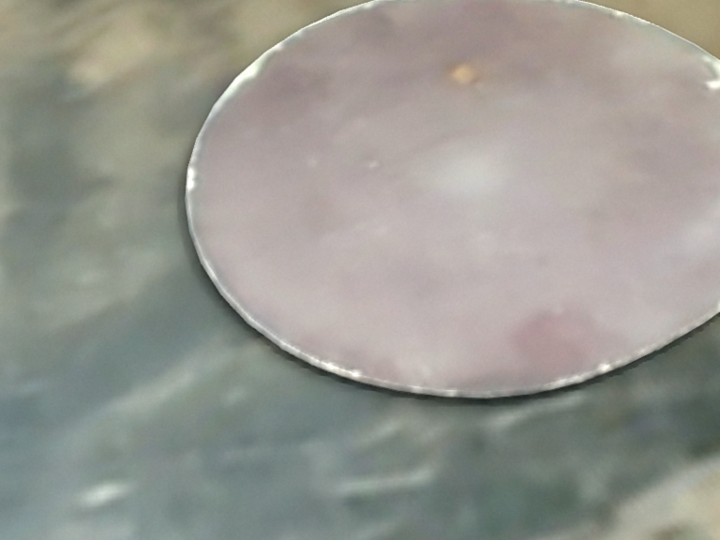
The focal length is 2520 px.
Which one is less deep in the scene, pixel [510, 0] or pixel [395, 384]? Pixel [395, 384].
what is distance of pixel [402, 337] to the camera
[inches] Roughly 19.6 inches.
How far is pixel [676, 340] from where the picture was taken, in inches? Roughly 19.6 inches.
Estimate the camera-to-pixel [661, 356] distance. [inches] Roughly 19.4 inches.
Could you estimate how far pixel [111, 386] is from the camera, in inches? Roughly 19.5 inches.
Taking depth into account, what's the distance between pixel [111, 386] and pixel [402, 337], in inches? Roughly 2.3 inches.
